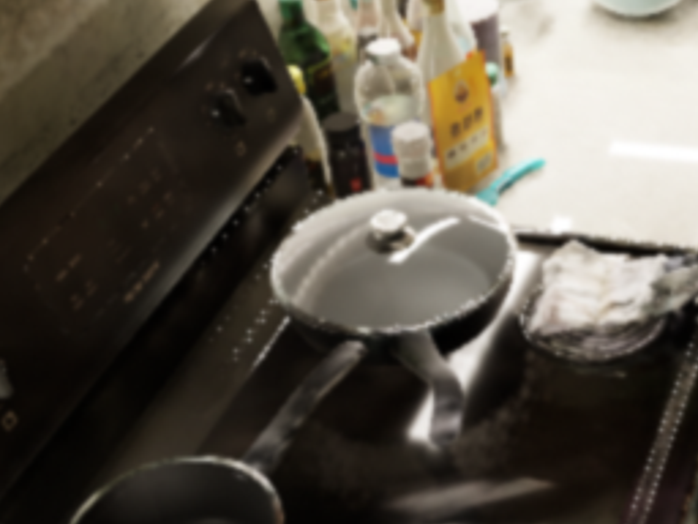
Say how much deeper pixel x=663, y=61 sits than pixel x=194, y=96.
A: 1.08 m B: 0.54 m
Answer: B
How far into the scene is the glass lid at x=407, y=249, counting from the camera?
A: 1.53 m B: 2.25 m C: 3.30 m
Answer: A
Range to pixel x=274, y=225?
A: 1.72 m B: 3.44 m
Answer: A
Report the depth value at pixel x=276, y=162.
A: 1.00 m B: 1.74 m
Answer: B
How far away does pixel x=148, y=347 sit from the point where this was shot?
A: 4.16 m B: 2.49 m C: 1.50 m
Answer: C
